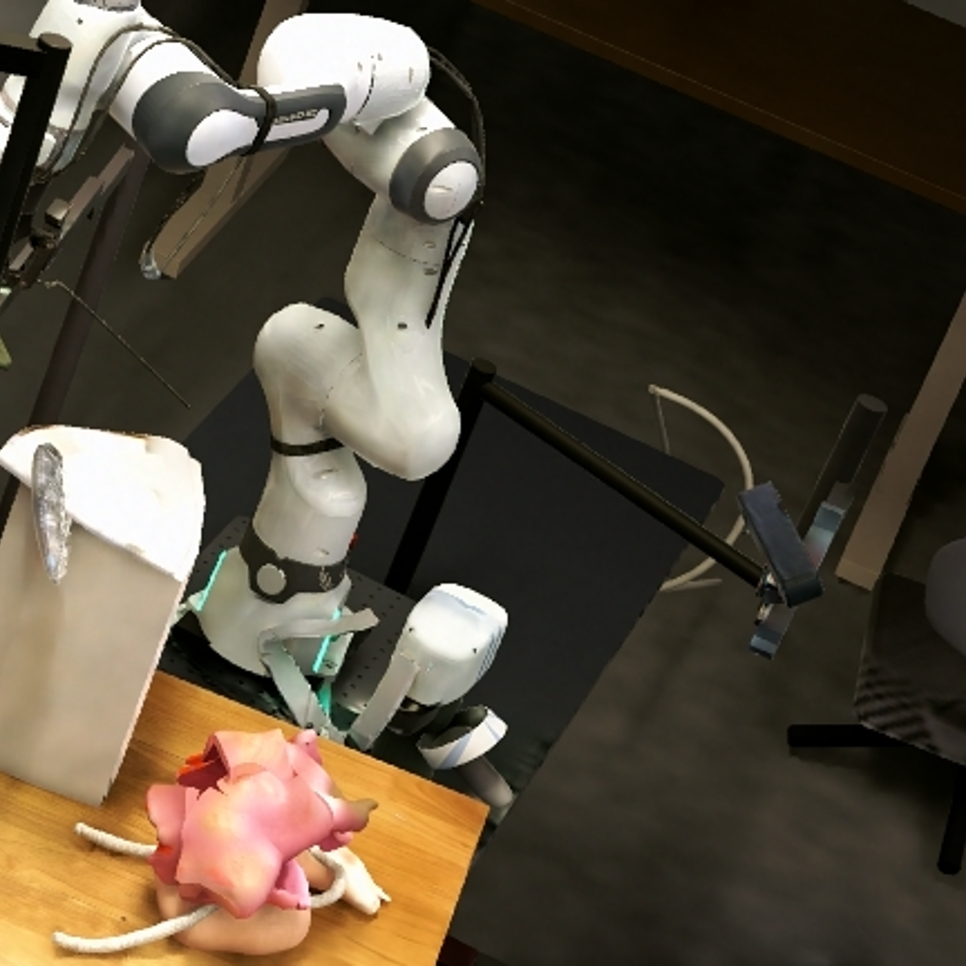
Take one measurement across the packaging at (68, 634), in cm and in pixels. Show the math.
Physical size ≈ 36.2 cm
Edges: (37, 786), (111, 431)
Apparent size = √((111 − 37)² + (786 − 431)²) = 363 px
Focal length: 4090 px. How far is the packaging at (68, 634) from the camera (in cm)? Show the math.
Depth = focal length × physical size / apparent size = 4090 × 36.2 / 363 = 407.9 cm
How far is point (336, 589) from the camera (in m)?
4.506
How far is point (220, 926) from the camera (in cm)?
387.4
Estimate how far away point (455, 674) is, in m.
4.355
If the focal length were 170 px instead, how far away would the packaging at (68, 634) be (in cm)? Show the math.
Depth = focal length × physical size / apparent size = 170 × 36.2 / 363 = 17.0 cm
